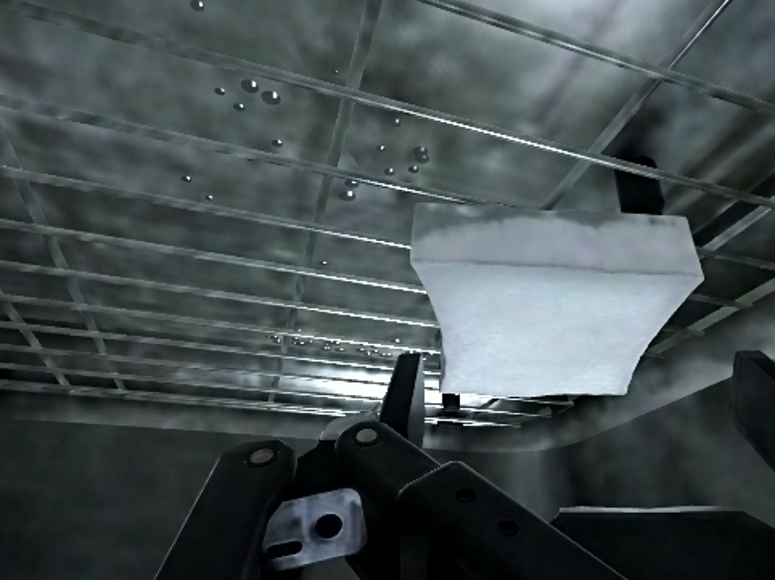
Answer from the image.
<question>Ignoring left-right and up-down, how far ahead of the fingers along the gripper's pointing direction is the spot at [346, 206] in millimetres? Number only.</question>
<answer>44</answer>
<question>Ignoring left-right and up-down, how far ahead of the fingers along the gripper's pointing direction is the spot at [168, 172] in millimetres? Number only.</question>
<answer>31</answer>
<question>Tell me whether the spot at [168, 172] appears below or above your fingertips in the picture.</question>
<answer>above</answer>
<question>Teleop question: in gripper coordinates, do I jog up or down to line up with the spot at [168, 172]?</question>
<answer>up</answer>
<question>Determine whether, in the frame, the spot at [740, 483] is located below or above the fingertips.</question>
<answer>below</answer>
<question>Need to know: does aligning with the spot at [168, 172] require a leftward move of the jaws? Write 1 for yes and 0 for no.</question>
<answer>1</answer>
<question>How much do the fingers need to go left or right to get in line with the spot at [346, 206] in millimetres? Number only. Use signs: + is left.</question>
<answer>+76</answer>
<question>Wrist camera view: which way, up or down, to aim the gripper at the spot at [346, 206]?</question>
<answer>up</answer>
